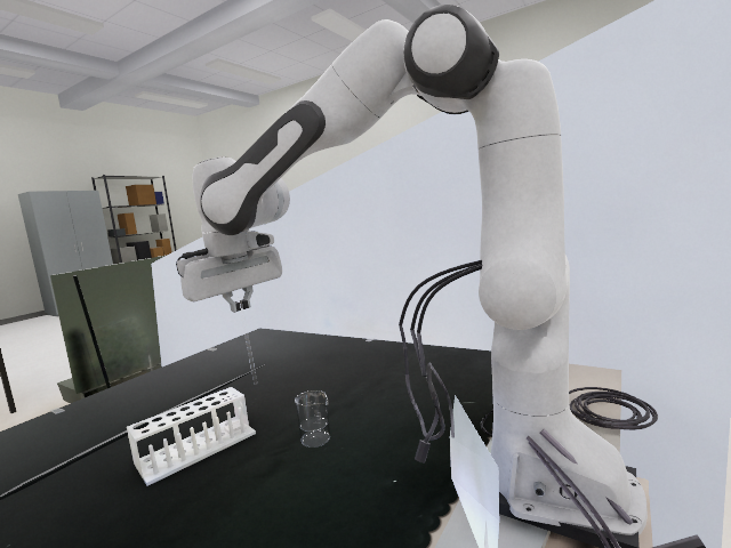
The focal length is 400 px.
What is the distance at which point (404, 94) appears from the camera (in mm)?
612

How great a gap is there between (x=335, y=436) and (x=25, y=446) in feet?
2.459

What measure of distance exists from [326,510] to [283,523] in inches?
2.74

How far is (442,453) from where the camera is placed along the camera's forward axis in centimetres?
78.0

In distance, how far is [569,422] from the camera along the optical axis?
586mm

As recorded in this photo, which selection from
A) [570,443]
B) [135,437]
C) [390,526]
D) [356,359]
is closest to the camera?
[570,443]

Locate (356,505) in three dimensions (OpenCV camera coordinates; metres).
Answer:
(-0.014, 0.388, 0.666)

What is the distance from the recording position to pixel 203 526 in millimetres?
649

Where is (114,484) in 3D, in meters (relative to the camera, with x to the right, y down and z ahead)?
(-0.490, 0.412, 0.777)

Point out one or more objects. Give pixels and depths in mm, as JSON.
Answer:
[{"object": "clear glass beaker", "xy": [310, 427], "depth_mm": 828}, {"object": "white test tube rack", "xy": [190, 453], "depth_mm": 842}]

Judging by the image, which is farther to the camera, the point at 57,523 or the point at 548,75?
the point at 57,523

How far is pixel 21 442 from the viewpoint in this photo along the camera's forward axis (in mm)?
971

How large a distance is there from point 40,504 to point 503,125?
1.027 metres

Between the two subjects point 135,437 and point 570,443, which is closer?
point 570,443

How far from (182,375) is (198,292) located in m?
0.707

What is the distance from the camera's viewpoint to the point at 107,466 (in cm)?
84.0

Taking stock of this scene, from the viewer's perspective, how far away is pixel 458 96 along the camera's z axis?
51.6 centimetres

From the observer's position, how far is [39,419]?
42.65 inches
